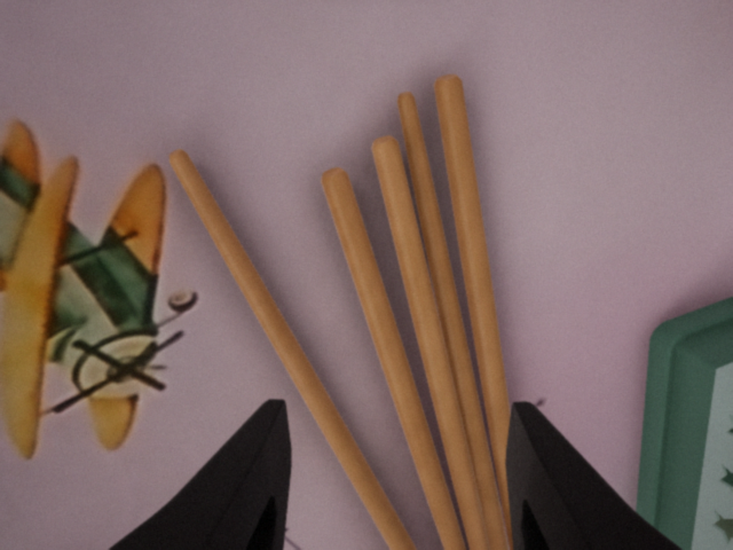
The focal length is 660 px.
Taking the surface at (x=205, y=532) as the reference, how far behind it is the chopstick at (x=198, y=193) in depth in centimetres? Digits only. 6.5
What's the depth of the surface at (x=442, y=487) in this frame in centimetres? Digits only. 19.4
How far apart are the surface at (x=410, y=136) and the chopstick at (x=198, y=193) in real space, point to point in centimetres? Digits only. 4.8
